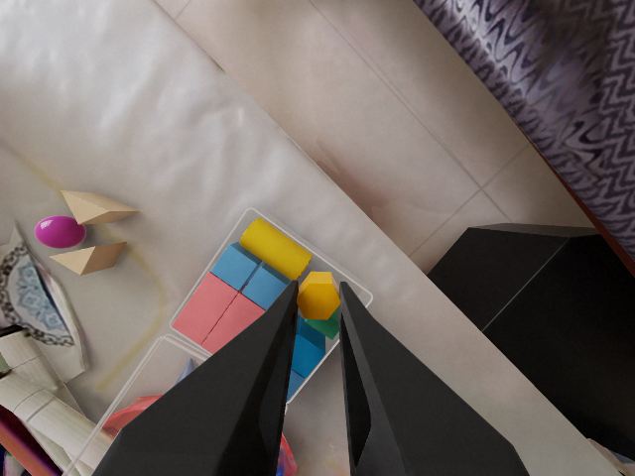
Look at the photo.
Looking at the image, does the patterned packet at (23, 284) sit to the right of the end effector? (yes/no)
no
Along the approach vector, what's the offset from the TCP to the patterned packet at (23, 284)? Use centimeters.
2 cm
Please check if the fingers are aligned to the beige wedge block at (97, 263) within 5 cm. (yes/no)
no
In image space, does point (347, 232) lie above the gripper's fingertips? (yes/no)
yes
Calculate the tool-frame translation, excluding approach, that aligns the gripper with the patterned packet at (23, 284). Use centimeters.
20 cm to the left, 2 cm down
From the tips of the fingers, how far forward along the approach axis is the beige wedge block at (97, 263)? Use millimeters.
18 mm
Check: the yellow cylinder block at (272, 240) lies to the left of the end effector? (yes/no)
yes
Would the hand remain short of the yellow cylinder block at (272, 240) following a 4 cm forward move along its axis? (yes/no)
no
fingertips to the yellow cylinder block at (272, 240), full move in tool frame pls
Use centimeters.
3 cm to the left, 2 cm up, 2 cm forward
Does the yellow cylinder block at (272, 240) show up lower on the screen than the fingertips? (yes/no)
no
